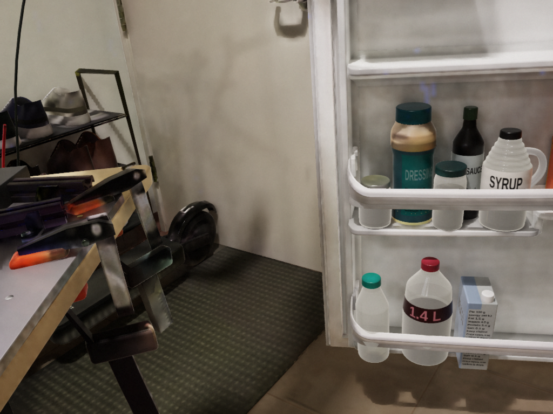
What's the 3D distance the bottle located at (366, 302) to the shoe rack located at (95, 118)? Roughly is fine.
About 113 centimetres.

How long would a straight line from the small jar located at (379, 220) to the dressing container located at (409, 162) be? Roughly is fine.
About 13 centimetres.

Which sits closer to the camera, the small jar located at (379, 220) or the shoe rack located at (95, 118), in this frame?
The small jar.

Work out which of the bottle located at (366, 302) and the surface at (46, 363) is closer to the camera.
The bottle located at (366, 302).

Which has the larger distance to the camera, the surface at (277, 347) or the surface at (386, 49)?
The surface at (277, 347).

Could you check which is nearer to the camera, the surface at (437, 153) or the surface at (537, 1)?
The surface at (537, 1).

